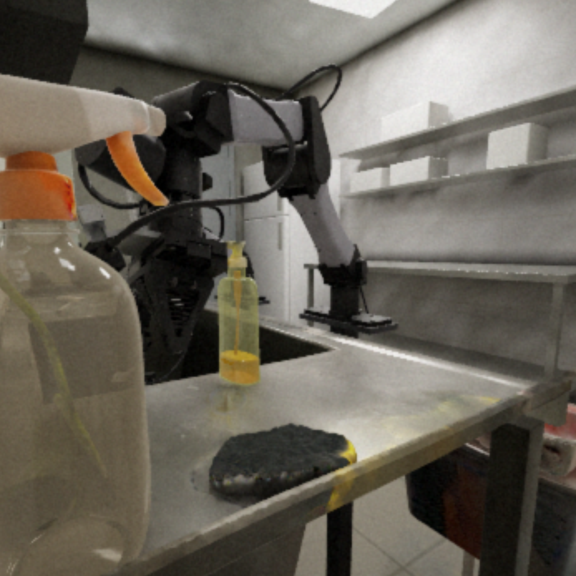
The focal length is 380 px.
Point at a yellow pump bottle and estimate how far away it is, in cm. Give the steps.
Location: (234, 317)
Edge pixels: (237, 267), (240, 384)
Span in the image = √((240 - 237)² + (384 - 267)²) = 117 px
Actual span ≈ 14.4 cm
Depth = focal length × actual span / span in the image = 380 × 14.4 / 117 = 46.8 cm
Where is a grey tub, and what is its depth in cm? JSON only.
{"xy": [553, 565], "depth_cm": 60.1}
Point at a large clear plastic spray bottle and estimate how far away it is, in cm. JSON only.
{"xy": [35, 301], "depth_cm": 14.9}
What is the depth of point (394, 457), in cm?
25.3
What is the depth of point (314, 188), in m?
0.599
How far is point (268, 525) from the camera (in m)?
0.214
